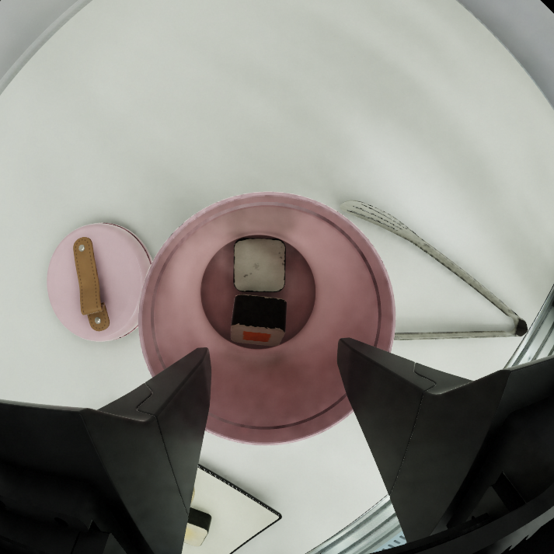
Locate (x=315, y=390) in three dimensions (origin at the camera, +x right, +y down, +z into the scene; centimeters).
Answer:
(2.1, 5.8, 15.2)

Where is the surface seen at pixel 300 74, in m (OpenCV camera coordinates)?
(0.027, -0.203, 0.264)

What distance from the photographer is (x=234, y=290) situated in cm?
25.8

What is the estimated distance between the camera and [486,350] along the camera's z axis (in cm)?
29.5

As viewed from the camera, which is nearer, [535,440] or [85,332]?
[535,440]

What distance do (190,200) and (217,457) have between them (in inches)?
9.97

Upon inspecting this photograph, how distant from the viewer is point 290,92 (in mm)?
264

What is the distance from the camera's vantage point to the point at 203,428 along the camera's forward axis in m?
0.084

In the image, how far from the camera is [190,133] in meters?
0.257

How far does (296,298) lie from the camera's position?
0.263 m

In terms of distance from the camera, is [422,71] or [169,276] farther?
[422,71]

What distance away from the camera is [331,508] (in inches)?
11.32

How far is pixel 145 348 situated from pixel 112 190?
0.206 metres

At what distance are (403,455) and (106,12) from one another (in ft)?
1.549

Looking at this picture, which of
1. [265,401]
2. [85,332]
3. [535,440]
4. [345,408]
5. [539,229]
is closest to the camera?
[535,440]

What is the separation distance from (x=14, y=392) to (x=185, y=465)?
1.136 feet

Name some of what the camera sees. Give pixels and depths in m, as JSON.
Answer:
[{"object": "pink lid", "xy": [81, 287], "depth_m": 0.225}, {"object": "sushi", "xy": [263, 263], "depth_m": 0.234}]

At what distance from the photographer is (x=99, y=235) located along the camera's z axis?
0.231 meters
